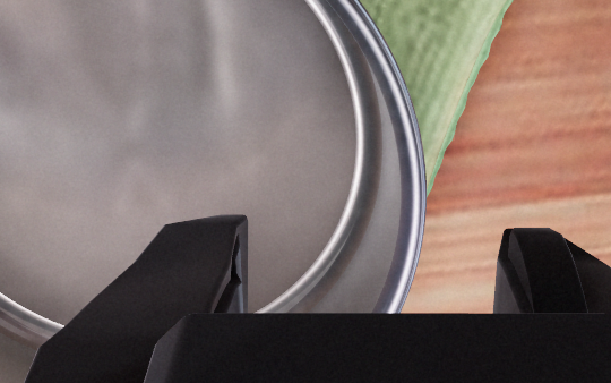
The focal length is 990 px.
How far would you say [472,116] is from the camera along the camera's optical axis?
6.92 inches

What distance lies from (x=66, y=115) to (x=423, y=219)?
2.58 inches

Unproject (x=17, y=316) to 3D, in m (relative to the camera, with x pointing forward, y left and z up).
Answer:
(0.184, 0.053, -0.023)

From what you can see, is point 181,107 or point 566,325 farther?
point 181,107

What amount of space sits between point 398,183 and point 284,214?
3.4cm

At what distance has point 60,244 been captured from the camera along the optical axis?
0.585 feet

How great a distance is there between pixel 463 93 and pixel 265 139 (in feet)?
0.116

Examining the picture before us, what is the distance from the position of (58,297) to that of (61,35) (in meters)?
0.049

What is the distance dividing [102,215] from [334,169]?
4.2 centimetres

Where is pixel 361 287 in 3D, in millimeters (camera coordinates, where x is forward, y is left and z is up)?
(162, -9, -16)

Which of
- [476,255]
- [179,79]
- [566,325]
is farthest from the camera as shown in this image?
[476,255]

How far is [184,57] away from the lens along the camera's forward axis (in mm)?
165

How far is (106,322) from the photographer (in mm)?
94

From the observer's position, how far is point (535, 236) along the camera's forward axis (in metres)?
0.110

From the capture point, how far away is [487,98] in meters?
0.174

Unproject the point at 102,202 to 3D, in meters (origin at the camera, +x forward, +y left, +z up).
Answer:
(0.175, 0.036, -0.002)

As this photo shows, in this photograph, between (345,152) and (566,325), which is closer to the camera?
(566,325)

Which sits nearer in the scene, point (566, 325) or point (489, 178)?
point (566, 325)

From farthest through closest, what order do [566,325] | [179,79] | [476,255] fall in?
[476,255] > [179,79] > [566,325]

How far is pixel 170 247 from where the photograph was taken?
0.368ft

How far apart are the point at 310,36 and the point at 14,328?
77mm

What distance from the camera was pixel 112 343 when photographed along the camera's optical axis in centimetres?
8.9

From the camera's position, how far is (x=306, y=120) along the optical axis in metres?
0.168
